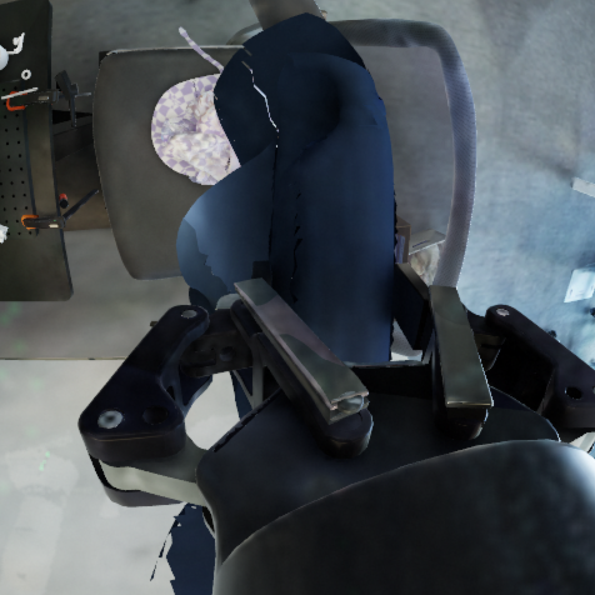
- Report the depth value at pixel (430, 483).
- 4.1 cm.
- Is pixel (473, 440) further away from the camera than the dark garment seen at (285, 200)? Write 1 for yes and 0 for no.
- 0
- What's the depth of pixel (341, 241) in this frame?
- 14.8 cm.
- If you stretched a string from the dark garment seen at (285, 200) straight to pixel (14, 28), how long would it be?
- 71.0 cm.
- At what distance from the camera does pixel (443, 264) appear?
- 51.1 cm.
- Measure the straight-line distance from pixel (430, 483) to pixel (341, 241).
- 11.5 cm.
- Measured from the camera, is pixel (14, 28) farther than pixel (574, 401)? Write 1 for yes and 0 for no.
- 1
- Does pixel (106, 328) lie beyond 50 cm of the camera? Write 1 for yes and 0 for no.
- 1
